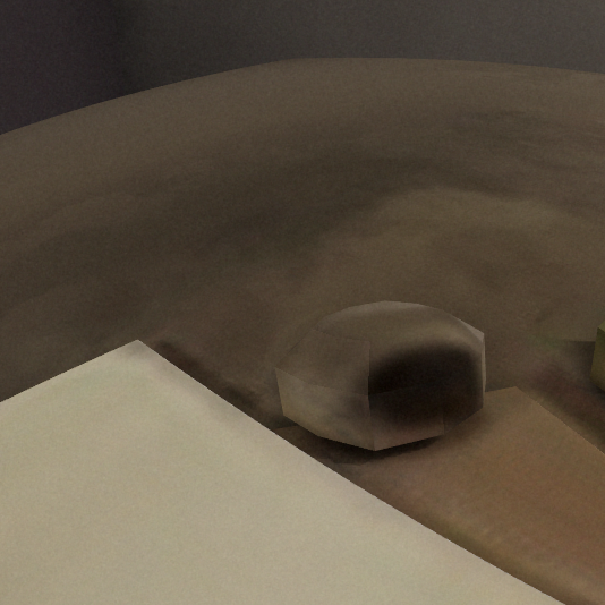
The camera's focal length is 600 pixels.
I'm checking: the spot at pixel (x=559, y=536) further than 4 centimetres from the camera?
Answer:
Yes
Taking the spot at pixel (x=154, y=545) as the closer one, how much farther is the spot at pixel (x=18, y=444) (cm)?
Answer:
2.0 centimetres
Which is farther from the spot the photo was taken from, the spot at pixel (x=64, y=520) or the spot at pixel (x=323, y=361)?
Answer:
The spot at pixel (x=323, y=361)
